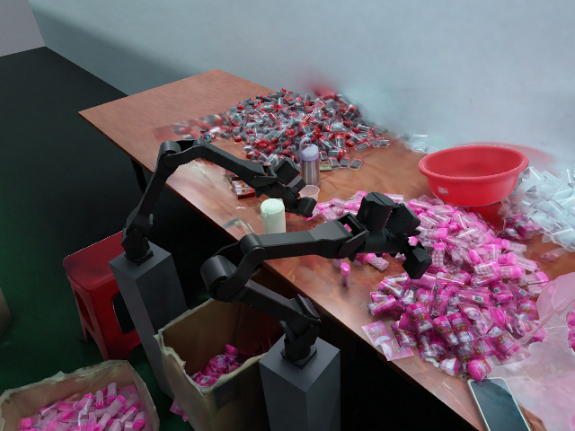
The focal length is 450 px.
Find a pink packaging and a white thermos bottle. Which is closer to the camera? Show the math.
Pink packaging: at (384, 301), depth ≈ 115.0 cm
White thermos bottle: at (274, 217), depth ≈ 126.8 cm
Depths: 115.0 < 126.8
Closer: pink packaging
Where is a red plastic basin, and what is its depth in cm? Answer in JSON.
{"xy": [455, 179], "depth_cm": 136.1}
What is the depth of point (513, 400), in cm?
93.1
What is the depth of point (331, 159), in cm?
179.2
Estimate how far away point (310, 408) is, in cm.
105.3
